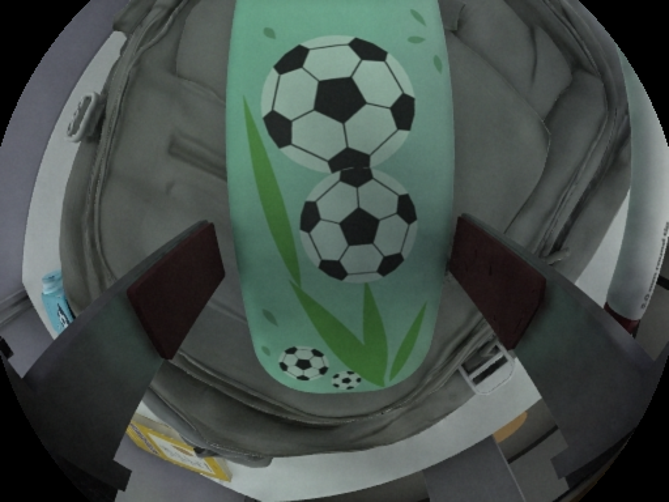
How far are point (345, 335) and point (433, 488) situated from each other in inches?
17.00

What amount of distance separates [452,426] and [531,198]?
0.281 metres

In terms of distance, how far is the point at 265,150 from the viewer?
0.067m

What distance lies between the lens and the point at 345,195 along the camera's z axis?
0.237ft

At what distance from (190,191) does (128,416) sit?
0.391ft

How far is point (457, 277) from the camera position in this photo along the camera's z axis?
76 millimetres

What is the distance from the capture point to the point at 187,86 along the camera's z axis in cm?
9.2

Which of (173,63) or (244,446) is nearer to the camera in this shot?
(173,63)

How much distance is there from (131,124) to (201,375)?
0.158 metres

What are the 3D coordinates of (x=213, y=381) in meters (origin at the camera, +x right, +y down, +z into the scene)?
(-0.078, 0.084, 0.127)

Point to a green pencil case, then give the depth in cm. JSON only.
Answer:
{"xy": [332, 83], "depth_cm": 6.1}

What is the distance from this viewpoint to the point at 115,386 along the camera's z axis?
0.092 feet

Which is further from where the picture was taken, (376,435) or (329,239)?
(376,435)

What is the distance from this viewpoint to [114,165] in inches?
3.58

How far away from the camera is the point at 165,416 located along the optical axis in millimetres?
118

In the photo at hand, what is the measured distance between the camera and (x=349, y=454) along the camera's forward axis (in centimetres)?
23.2

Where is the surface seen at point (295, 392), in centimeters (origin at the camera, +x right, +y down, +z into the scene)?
(-2.4, 8.8, 13.0)

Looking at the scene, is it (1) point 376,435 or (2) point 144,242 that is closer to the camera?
(2) point 144,242
